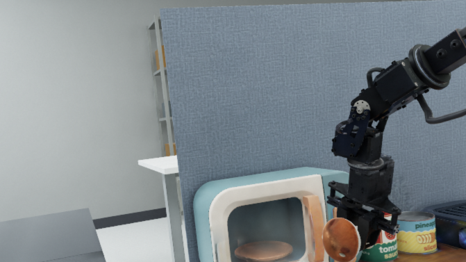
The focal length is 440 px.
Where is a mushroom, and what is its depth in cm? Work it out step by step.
Pixel: (339, 248)
Opposite edges: (322, 240), (360, 240)
Size in pixels = 360 - 322 = 38 px
Real size ≈ 4.3 cm
Distance from the camera = focal length · real size / size in pixels = 440 · 4.3 / 38 = 49.8 cm
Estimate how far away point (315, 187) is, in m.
0.629
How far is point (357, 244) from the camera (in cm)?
49.4
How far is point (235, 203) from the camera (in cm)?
59.7
